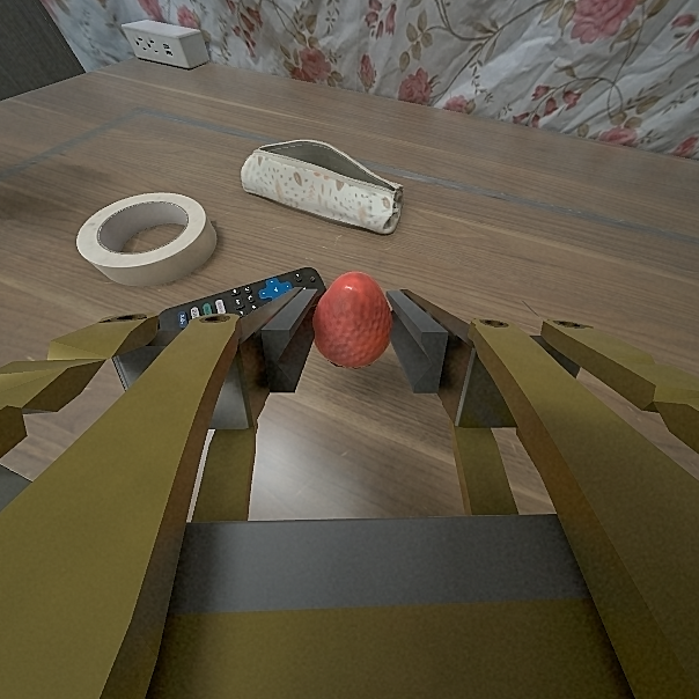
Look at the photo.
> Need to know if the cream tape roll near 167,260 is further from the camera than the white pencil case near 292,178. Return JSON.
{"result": false}
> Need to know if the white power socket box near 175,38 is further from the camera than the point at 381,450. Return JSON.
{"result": true}
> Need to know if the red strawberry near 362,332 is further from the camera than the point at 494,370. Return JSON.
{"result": true}
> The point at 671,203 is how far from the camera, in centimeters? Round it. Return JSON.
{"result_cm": 32}
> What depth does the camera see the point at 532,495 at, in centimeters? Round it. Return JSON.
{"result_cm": 16}
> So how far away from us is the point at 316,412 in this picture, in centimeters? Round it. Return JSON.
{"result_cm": 18}
